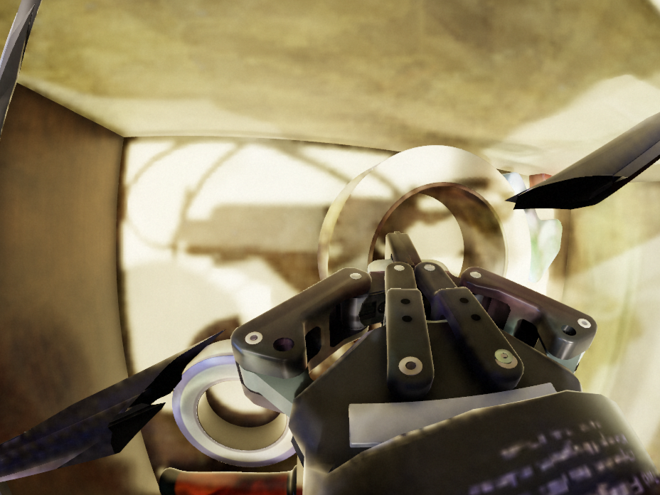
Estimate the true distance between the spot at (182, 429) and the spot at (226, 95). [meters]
0.182

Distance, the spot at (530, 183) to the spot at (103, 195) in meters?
0.280

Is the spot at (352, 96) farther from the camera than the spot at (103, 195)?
no

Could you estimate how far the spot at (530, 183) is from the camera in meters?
0.196

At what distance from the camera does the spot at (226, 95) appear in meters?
0.106

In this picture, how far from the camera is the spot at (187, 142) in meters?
0.164

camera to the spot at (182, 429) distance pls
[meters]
0.155

